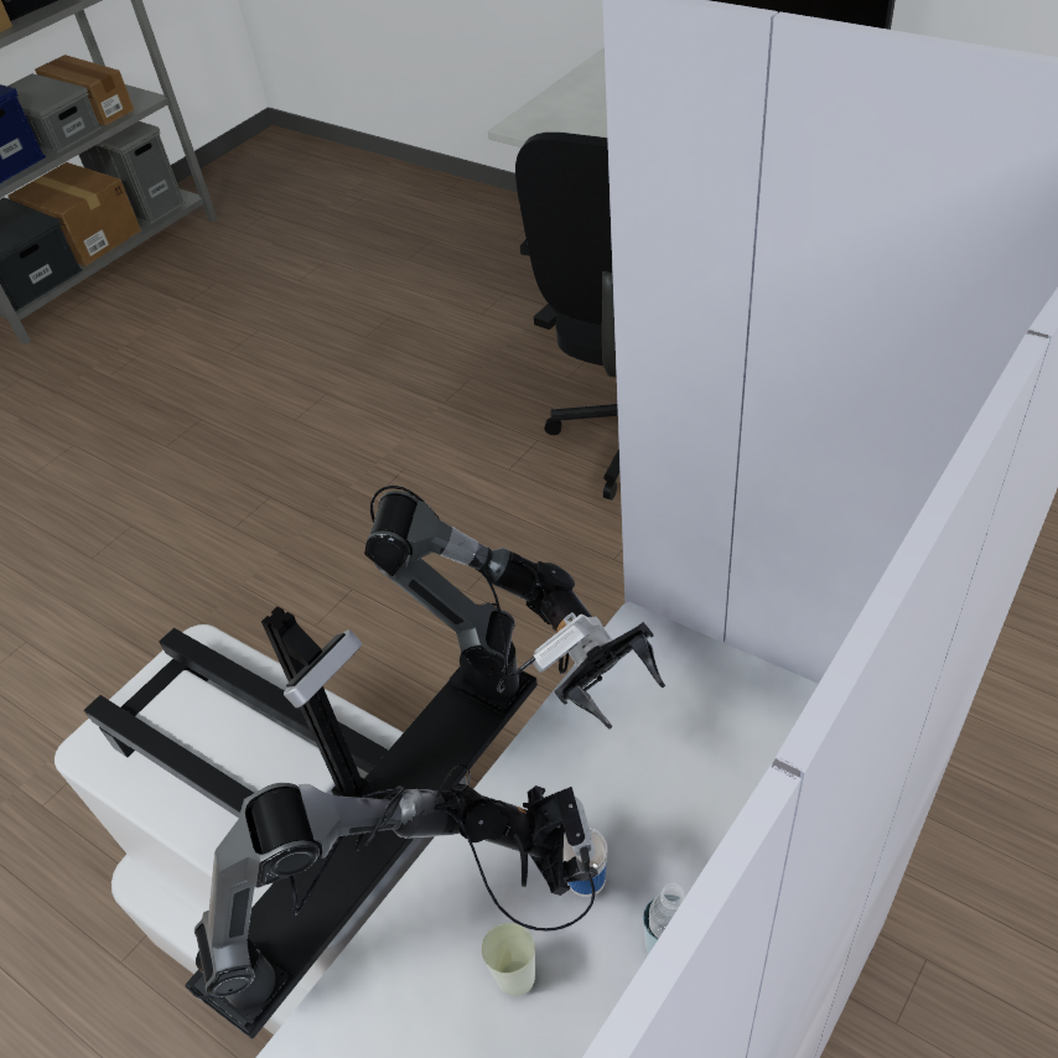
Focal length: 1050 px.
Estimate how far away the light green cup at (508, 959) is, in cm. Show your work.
Actual span ~ 7.6 cm
Edge pixels: (483, 959), (535, 959)
Span in pixels = 535 - 483 = 52 px
Distance from the camera = focal length * actual span / span in pixels = 1050 * 7.6 / 52 = 153.5 cm
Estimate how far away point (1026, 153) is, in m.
1.037
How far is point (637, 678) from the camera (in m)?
1.853
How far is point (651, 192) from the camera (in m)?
1.322
